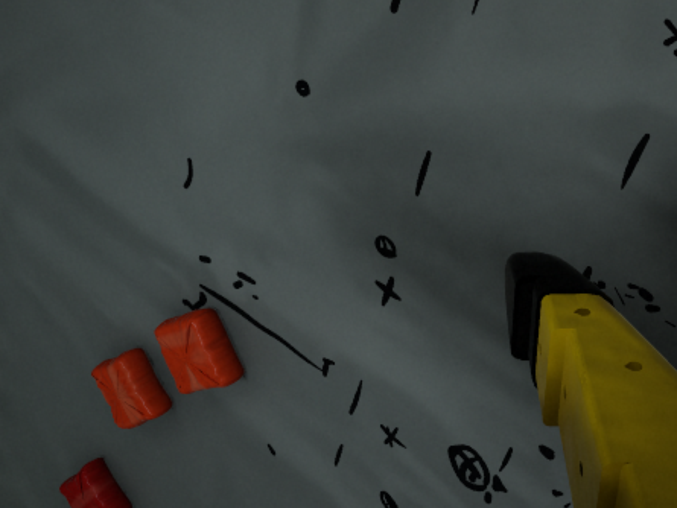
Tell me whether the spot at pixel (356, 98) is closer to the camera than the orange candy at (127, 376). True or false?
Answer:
True.
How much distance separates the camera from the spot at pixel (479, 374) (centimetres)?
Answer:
About 22 cm from the camera.
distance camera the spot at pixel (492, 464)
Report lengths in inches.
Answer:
9 in or so.
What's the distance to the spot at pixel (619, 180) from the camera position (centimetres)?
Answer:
Depth: 18 cm.
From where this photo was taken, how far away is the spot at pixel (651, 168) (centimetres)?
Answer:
I'd estimate 18 cm.
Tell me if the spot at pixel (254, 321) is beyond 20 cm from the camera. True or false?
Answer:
True.
